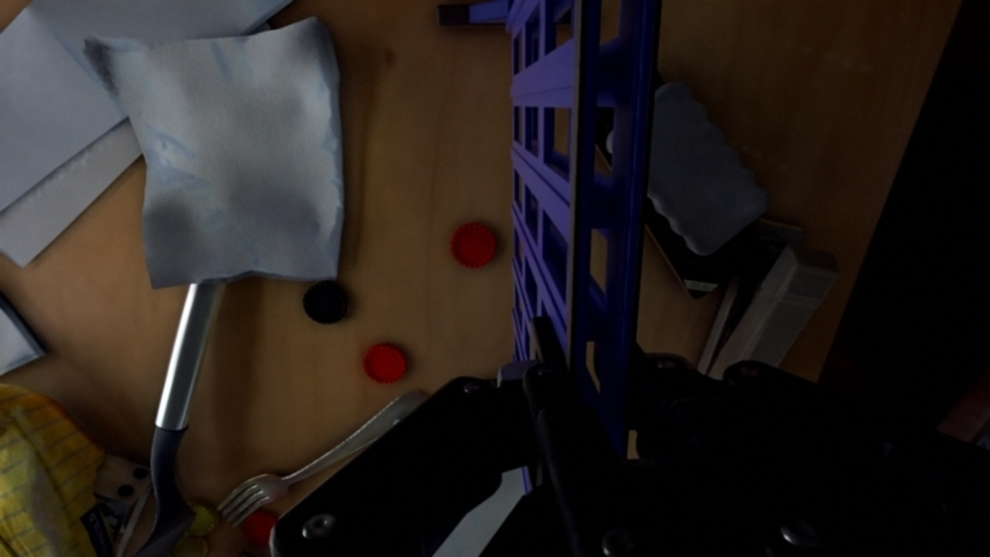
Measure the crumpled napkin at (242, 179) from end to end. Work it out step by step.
True size: about 15.0 cm
Edges: (219, 38), (259, 276)
Size in the image = sqrt((259 - 219)^2 + (276 - 38)^2) = 241 px
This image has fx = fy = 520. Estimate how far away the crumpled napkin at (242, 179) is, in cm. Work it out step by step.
Distance from the camera = focal length * true size / size in the image = 520 * 15.0 / 241 = 32.4 cm
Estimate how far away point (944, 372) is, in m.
0.523
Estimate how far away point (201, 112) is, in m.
0.324
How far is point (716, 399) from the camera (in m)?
0.105
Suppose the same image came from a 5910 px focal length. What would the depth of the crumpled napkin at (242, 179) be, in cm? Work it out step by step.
Distance from the camera = focal length * true size / size in the image = 5910 * 15.0 / 241 = 367.8 cm
